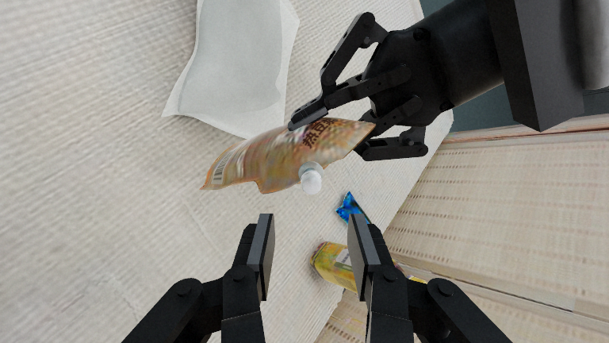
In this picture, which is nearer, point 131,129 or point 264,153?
point 264,153

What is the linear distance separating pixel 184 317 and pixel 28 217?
31.1 centimetres

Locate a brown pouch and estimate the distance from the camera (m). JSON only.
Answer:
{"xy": [337, 136], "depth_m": 0.219}

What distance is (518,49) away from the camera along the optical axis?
155mm

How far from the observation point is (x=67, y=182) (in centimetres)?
30.4

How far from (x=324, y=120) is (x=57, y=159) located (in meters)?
0.291

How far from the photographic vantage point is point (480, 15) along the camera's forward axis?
0.187m

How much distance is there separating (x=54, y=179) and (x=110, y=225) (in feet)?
0.243

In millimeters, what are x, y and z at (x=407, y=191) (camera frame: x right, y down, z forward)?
(275, 54, 745)

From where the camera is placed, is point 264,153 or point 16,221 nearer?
point 264,153

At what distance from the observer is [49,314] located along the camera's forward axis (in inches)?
11.54

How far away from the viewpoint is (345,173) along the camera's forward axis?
590 mm

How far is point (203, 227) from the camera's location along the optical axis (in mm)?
398

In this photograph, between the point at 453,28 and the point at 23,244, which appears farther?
the point at 23,244

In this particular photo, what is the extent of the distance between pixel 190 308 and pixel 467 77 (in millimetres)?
216

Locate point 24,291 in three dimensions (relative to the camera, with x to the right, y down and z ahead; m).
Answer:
(-0.283, 0.122, 0.282)

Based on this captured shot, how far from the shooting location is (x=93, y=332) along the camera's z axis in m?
0.317

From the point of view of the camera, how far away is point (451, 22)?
0.193 meters
